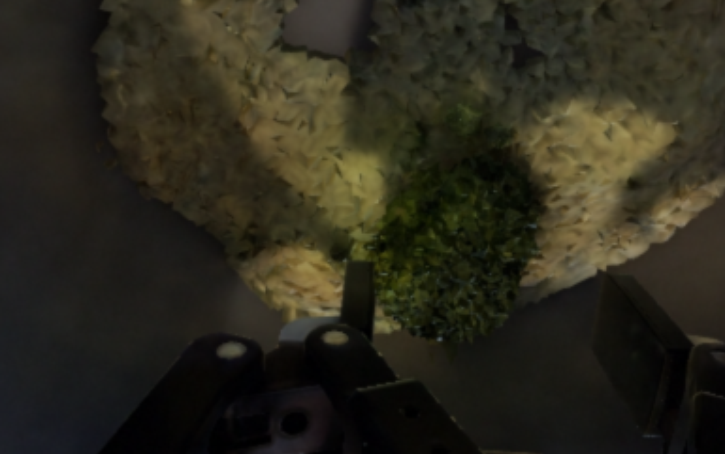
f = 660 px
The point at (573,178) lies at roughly 0.184 meters from the camera.
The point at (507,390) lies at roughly 0.200 meters from the camera.
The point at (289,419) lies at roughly 0.124 meters from the camera.
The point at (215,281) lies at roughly 0.196 meters from the camera.
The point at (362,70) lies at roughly 0.173 meters from the camera.
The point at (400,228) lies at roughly 0.180 meters from the camera.
